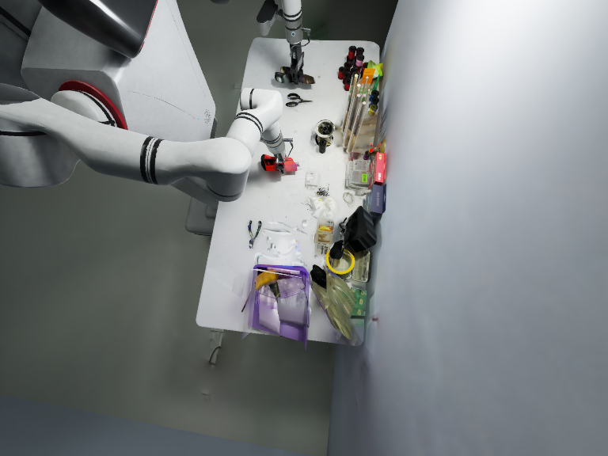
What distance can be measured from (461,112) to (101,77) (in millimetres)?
564

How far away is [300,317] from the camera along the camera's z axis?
25.96 inches

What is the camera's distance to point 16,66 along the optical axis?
32.5 centimetres

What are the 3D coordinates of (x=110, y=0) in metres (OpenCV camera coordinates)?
(-0.245, -0.288, 0.251)

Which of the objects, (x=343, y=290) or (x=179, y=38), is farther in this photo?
(x=343, y=290)

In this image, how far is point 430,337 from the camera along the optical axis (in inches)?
13.08

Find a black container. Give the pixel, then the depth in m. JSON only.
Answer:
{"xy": [356, 233], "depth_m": 0.635}

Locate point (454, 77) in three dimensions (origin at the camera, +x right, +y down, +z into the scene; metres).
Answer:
(0.261, -0.260, 0.344)

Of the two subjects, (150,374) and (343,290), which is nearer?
(343,290)

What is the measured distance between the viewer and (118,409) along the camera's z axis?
135.7 centimetres

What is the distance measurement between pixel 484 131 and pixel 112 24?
50.6 cm

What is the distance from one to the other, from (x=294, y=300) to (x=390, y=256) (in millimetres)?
337

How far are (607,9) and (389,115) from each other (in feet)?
1.956

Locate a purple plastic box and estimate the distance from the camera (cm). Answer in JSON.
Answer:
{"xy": [253, 321], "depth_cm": 69.7}

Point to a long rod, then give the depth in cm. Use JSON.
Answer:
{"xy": [359, 121], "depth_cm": 61.6}

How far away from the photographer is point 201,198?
3.302 feet

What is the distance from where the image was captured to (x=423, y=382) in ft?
1.101

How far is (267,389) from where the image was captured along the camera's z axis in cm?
132.9

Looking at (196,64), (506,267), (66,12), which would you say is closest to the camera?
(506,267)

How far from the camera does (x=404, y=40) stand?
0.637 m
